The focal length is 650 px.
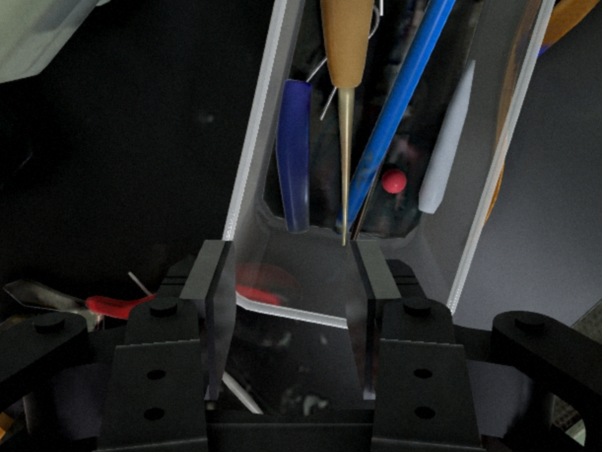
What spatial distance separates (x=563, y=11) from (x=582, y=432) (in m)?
0.305

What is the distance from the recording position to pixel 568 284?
10.74 inches

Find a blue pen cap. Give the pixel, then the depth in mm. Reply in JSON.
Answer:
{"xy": [288, 153], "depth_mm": 229}

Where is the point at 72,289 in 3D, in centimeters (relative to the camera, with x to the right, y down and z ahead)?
(-9.7, 2.7, 27.6)

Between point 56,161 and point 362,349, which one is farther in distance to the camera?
point 56,161

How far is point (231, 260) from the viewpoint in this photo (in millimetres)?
152

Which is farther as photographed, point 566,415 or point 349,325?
point 566,415

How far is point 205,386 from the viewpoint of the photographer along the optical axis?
0.124m

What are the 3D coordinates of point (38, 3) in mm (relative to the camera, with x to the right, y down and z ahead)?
(-69, -58, 170)

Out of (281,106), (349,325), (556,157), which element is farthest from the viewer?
(556,157)

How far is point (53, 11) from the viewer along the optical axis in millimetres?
178

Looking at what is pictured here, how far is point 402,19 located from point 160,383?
17.5 cm

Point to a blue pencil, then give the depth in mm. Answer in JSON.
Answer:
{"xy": [419, 52], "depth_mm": 203}

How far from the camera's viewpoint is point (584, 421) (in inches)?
3.71

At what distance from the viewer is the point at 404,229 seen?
248mm

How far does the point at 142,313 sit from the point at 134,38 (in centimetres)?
15.8

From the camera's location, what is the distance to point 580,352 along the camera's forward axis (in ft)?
0.335

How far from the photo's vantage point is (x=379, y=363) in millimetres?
89

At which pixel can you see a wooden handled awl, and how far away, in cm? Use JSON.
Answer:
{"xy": [344, 16], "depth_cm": 21.1}

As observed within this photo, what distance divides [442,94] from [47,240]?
16.9cm
